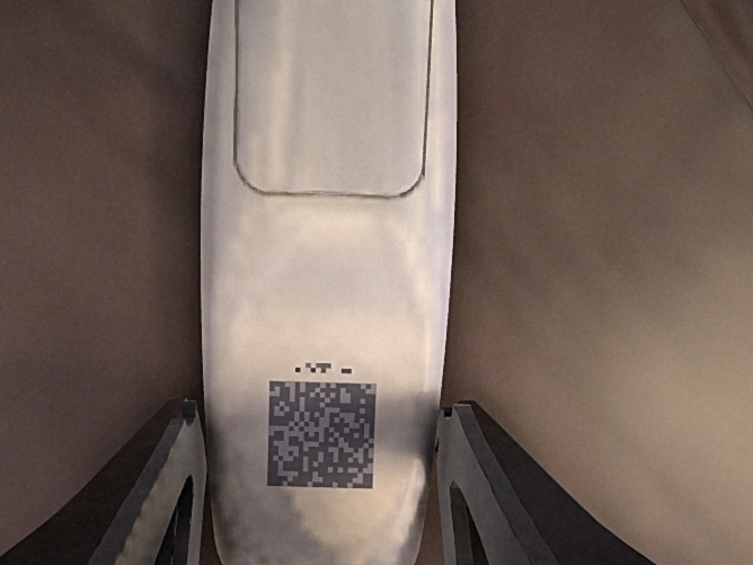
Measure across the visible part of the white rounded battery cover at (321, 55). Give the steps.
Physical size ≈ 2.6 cm
Opposite edges: (239, 55), (428, 57)
Size in the image = sqrt((428 - 239)^2 + (57 - 55)^2) = 189 px
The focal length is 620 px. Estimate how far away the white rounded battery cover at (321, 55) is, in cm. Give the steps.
Distance from the camera = focal length * physical size / size in the image = 620 * 2.6 / 189 = 8.5 cm
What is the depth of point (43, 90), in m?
0.11
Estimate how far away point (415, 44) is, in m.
0.09
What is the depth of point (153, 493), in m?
0.07
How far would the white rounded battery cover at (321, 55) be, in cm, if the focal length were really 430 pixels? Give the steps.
Distance from the camera = focal length * physical size / size in the image = 430 * 2.6 / 189 = 5.9 cm
